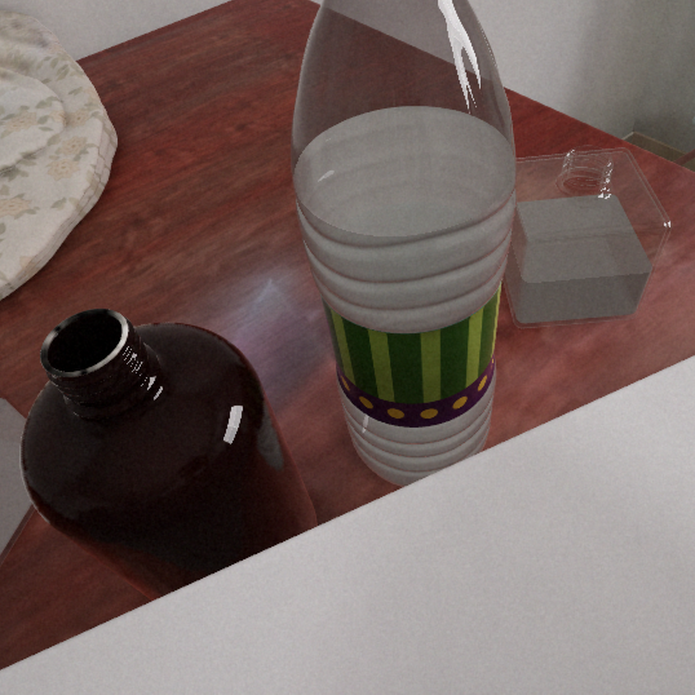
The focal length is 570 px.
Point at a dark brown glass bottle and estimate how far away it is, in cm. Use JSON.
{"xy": [162, 472], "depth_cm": 15.1}
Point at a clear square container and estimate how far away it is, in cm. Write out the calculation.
Location: (610, 207)
Endpoints: (578, 146), (593, 322)
Size in the image = √((593 − 578)² + (322 − 146)²) = 177 px
Real size ≈ 9.4 cm
Depth = focal length × real size / size in the image = 570 × 9.4 / 177 = 30.3 cm
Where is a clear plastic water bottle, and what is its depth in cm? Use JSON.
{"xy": [367, 140], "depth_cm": 13.1}
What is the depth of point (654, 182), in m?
0.391
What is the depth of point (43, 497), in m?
0.154
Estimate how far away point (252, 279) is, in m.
0.369
